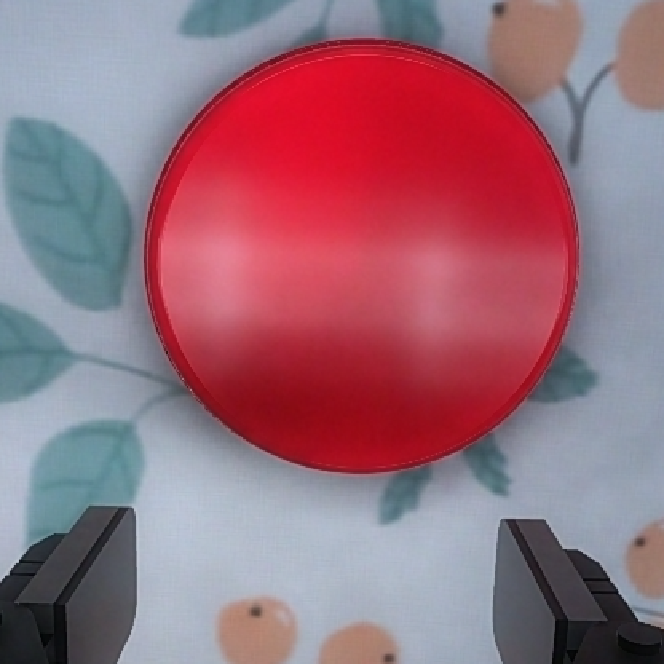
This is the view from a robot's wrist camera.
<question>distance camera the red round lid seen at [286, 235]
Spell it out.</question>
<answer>Nineteen centimetres.</answer>
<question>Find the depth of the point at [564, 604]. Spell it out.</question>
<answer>Eleven centimetres.</answer>
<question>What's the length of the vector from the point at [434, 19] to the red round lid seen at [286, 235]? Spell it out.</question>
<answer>Six centimetres.</answer>
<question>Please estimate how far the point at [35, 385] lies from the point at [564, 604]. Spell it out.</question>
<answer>Fourteen centimetres.</answer>
